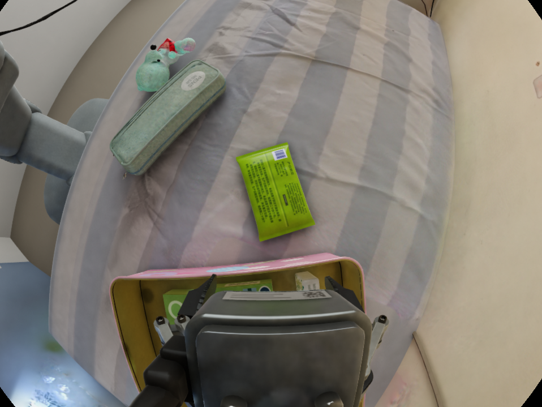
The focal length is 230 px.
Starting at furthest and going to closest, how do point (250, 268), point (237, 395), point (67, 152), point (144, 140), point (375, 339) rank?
point (67, 152), point (144, 140), point (250, 268), point (375, 339), point (237, 395)

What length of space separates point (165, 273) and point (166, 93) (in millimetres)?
236

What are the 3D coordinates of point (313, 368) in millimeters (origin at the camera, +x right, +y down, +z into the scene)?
(8, 33, 36)

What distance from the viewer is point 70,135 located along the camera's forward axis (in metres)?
0.486

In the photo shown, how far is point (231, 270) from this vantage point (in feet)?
0.750

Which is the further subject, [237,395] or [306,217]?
[306,217]

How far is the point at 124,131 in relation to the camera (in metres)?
0.256

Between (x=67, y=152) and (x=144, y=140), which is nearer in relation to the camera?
(x=144, y=140)

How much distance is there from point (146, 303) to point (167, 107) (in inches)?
10.56

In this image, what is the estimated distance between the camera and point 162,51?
0.898 feet

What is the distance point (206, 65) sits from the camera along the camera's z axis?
27.3 cm

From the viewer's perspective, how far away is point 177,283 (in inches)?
10.37

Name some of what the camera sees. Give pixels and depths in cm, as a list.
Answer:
- green pencil case (182, 108): 25.8 cm
- turquoise plush bear (159, 75): 27.0 cm
- green packet (272, 185): 26.4 cm

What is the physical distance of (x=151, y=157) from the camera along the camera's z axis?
0.880 feet

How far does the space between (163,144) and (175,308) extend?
0.209 m

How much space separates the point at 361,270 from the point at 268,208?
0.407 feet

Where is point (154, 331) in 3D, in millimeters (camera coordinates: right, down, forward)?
(-163, 182, 253)

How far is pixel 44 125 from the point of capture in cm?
41.2
